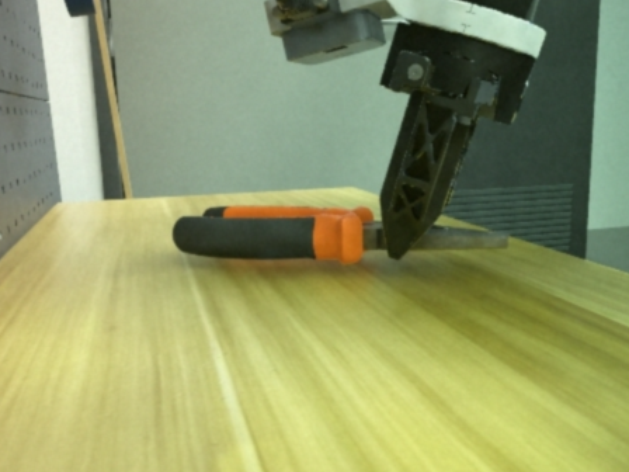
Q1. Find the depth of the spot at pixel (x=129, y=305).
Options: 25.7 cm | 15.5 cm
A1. 25.7 cm

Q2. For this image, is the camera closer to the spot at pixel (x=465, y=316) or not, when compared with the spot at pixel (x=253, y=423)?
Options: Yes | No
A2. No

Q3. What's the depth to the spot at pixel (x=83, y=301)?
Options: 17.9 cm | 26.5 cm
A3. 26.5 cm

